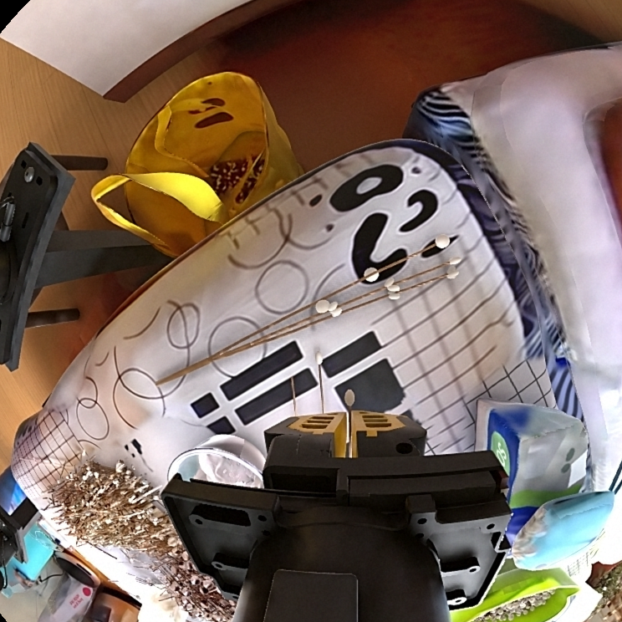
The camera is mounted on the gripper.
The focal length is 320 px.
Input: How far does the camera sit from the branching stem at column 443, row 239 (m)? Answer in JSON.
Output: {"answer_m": 0.180}
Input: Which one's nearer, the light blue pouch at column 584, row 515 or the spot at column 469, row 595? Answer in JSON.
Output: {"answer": "spot at column 469, row 595"}
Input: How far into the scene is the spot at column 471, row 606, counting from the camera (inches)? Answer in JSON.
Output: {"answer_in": 2.7}
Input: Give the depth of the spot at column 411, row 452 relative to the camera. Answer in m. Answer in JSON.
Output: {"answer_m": 0.090}
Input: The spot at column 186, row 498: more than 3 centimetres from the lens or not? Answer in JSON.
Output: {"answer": true}
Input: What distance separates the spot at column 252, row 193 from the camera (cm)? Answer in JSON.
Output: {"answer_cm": 27.1}
